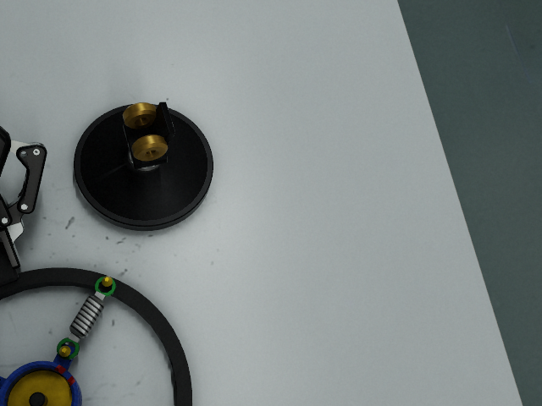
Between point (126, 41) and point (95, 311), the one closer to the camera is point (95, 311).
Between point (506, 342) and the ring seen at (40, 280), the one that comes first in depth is the ring seen at (40, 280).
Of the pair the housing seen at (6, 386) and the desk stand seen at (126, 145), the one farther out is the desk stand.
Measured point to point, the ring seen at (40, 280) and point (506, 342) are 118.4 cm apart.
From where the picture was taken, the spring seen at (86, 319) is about 51.5 cm away.
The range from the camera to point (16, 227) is 51.8 cm.
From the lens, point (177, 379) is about 51.9 cm away.
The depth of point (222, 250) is 58.5 cm.
